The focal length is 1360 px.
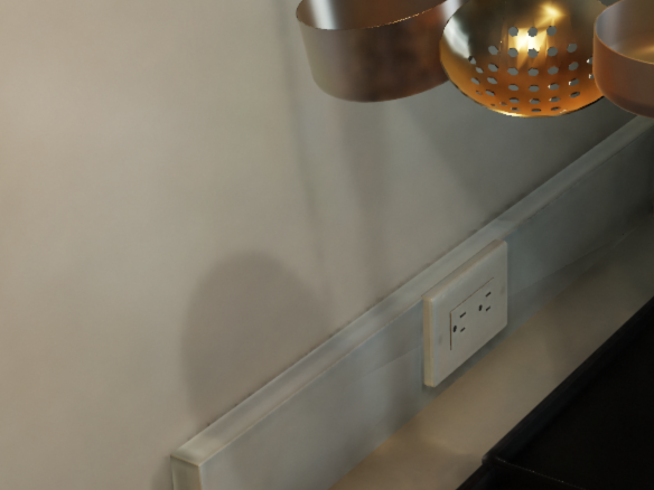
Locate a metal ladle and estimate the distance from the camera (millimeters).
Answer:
[355,37], 562 millimeters

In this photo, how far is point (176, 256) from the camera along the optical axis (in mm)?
815

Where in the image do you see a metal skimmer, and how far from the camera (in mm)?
(575, 15), 572 mm

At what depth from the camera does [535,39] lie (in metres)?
0.58

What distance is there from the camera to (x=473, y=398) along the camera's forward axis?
3.495ft

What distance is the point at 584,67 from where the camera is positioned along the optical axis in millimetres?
563

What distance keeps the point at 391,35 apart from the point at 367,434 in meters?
0.49

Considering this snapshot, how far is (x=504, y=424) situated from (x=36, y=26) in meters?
0.51

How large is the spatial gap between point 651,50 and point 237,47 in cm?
33.2

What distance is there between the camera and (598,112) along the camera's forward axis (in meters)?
1.27

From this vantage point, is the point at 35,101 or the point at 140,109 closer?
the point at 35,101

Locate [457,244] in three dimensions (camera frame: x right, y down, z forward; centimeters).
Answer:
(10.5, 0.0, 110.2)

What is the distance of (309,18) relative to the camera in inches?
24.03

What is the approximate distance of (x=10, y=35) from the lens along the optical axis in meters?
0.67

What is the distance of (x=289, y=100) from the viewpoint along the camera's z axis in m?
0.88

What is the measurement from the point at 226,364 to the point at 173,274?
0.300 feet

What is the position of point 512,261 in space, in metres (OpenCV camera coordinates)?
(0.151, 0.013, 1.121)
